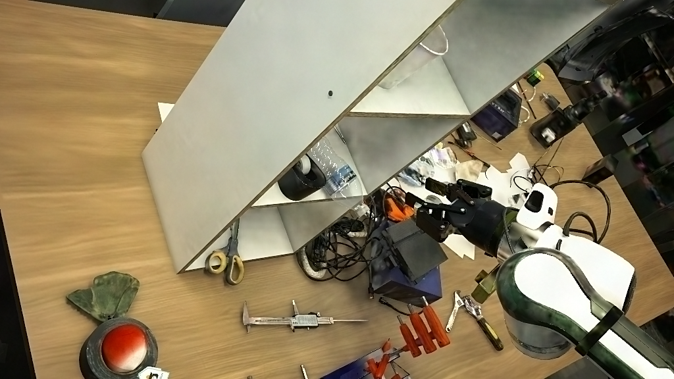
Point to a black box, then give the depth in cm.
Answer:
(424, 248), 158.4 cm

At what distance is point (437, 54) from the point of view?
87.3cm

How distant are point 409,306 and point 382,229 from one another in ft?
1.112

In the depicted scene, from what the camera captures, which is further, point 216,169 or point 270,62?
point 216,169

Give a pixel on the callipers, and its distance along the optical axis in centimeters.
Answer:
[312, 316], 140.9 centimeters

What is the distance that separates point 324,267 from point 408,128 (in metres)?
0.470

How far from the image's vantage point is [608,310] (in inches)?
27.02

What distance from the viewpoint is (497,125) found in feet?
7.383

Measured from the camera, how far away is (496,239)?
0.876 meters

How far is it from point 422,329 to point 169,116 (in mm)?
695

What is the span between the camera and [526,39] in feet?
3.180

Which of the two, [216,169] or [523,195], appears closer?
[216,169]

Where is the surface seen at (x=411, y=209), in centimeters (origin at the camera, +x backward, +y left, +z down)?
(-177.3, -21.6, 5.8)

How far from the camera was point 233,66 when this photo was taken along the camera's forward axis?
1.066m

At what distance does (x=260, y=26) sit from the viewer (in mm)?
998

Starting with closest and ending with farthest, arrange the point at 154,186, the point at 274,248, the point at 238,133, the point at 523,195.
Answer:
the point at 238,133 → the point at 154,186 → the point at 274,248 → the point at 523,195

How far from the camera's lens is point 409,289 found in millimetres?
1553

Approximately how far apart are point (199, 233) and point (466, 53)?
607 millimetres

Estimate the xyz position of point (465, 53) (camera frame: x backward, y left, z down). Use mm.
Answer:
(-1057, -224, -236)

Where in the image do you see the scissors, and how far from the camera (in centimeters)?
[232,250], 135.3 centimeters
